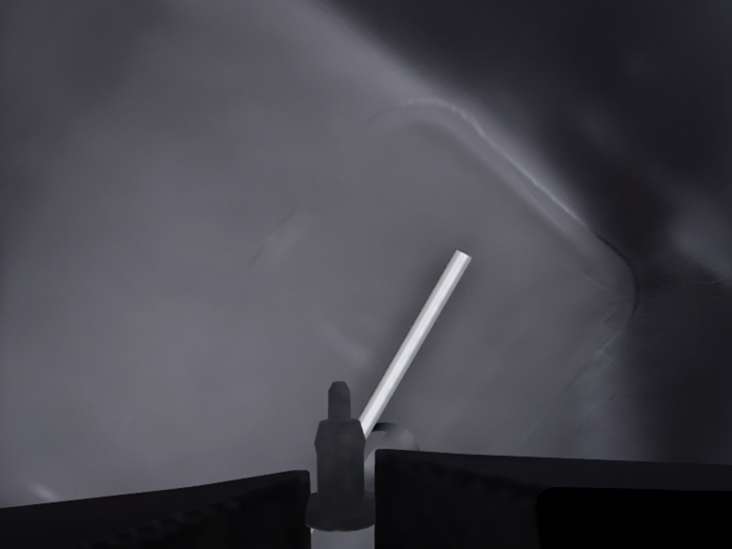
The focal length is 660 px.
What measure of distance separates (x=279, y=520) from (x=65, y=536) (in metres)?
0.036

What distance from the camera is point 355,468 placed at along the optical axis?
8.1cm

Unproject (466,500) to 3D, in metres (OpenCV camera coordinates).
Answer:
(0.004, 0.008, 0.025)

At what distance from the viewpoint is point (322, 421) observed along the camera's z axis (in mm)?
83

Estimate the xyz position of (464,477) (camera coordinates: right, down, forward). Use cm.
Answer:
(0.4, 0.8, 2.5)

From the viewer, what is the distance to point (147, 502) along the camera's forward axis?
0.041 meters

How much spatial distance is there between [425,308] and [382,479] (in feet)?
0.275

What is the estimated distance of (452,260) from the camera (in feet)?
0.468

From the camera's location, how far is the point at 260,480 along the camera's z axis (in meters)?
0.063

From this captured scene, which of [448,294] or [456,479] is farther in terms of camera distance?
[448,294]

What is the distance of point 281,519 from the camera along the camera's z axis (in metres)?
0.062

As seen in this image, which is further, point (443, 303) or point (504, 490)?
point (443, 303)

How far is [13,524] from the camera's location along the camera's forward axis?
31 millimetres

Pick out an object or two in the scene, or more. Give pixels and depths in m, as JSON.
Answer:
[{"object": "dark grey clip", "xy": [345, 436], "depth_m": 0.081}]

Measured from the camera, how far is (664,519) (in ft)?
0.122

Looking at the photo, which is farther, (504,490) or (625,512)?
(625,512)

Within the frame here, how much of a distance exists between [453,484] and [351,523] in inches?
2.16

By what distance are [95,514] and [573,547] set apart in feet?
0.101
